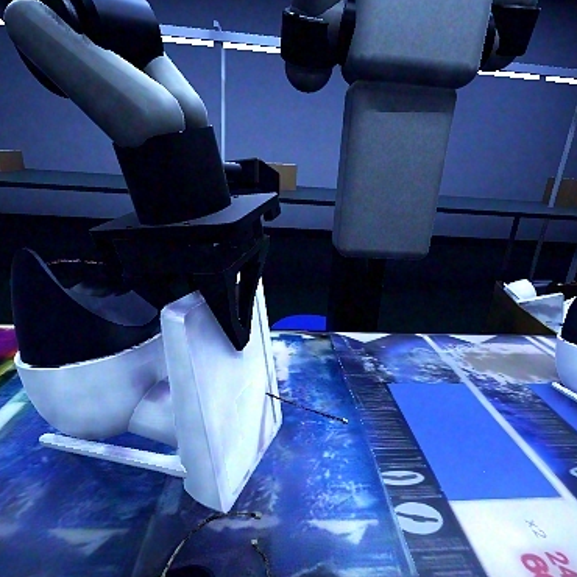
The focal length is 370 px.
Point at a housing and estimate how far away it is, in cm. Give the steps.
Pixel: (136, 361)
Edges: (19, 346), (280, 404)
Size in pixels = sqrt((280 - 19)^2 + (404 - 346)^2) = 267 px
Physical size ≈ 19.8 cm
Depth = focal length * physical size / size in pixels = 370 * 19.8 / 267 = 27.4 cm
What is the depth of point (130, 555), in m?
0.265
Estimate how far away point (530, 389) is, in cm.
50.6
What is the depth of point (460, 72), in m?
0.534
